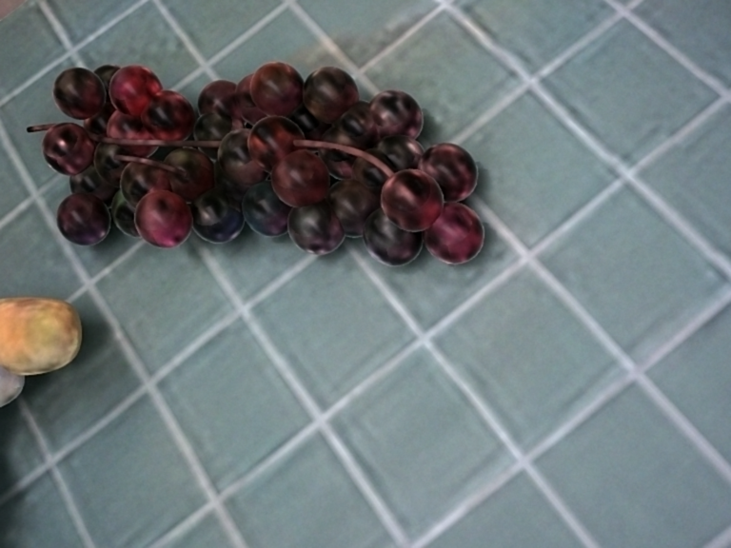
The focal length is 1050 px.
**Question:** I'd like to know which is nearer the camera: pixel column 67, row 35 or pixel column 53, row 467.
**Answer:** Pixel column 53, row 467

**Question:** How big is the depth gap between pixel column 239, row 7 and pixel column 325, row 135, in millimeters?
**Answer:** Approximately 62 millimetres

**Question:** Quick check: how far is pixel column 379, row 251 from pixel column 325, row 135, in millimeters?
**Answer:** Approximately 46 millimetres

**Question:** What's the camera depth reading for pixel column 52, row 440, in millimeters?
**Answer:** Approximately 332 millimetres

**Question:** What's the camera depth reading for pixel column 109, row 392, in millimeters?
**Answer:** Approximately 334 millimetres

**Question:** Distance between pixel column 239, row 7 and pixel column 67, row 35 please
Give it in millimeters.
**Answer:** Approximately 74 millimetres

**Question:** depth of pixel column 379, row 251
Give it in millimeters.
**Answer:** Approximately 308 millimetres

